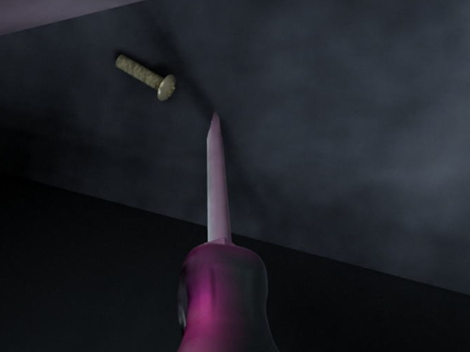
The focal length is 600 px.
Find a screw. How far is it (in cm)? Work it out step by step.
Pixel: (131, 65)
Edges: (116, 62), (173, 90)
Size in pixels = √((173 - 116)² + (90 - 62)²) = 64 px
Physical size ≈ 2.8 cm
Depth = focal length · physical size / size in pixels = 600 · 2.8 / 64 = 26.2 cm
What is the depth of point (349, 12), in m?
0.234
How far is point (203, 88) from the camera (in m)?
0.263
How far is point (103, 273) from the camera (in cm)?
23.3
